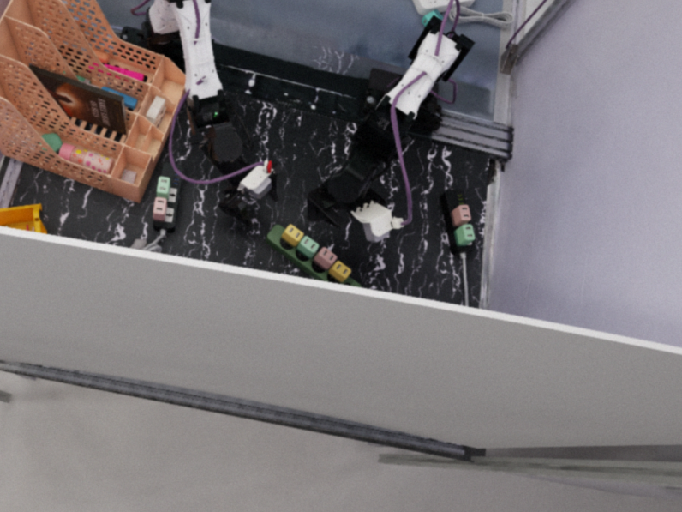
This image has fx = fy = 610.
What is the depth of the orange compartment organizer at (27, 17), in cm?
135.5
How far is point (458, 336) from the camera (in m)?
0.486
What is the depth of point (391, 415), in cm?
110.2
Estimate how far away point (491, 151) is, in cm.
156.6
